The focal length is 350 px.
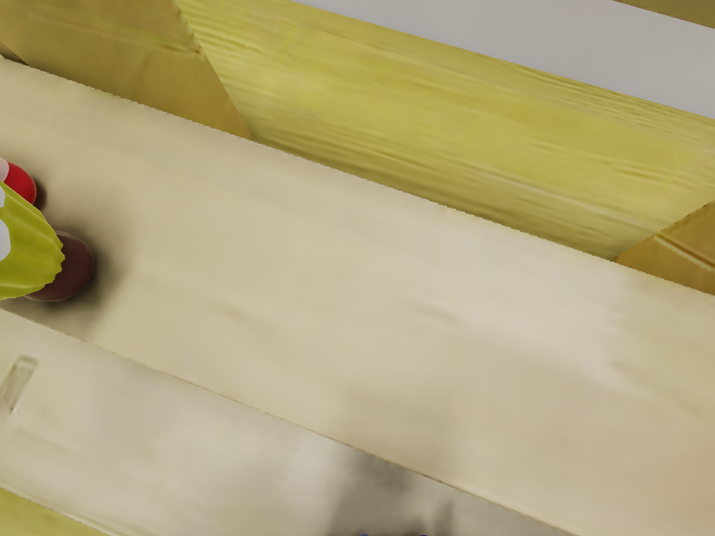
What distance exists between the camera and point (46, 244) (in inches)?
3.06

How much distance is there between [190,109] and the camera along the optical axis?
7.11 inches

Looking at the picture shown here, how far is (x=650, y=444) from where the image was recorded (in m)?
0.066

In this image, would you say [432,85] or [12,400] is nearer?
[12,400]

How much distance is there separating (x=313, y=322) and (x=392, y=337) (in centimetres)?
1.9

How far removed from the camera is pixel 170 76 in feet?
0.543

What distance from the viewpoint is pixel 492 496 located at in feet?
0.220

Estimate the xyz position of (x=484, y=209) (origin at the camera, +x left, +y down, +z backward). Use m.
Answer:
(-0.078, -0.034, -0.202)

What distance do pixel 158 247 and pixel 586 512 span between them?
0.117 meters

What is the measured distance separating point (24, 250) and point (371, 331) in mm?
68

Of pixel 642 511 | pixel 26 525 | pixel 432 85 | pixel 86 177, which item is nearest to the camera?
pixel 642 511

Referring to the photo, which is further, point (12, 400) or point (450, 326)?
point (12, 400)

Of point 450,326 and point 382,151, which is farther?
point 382,151

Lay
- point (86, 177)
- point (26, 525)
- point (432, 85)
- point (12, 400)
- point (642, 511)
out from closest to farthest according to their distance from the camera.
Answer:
point (642, 511)
point (86, 177)
point (12, 400)
point (26, 525)
point (432, 85)

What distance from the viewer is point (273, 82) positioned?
24.8 cm

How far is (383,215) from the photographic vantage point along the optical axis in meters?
0.091

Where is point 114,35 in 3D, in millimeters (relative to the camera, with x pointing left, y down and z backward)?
(82, -80, -140)

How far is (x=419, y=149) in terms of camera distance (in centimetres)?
22.0

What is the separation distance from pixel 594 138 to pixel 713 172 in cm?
7.4

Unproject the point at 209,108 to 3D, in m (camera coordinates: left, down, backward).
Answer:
(0.071, -0.078, -0.191)

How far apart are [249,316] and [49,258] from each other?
40mm

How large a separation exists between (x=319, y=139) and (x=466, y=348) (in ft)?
0.613

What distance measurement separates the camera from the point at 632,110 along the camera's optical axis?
0.703 feet
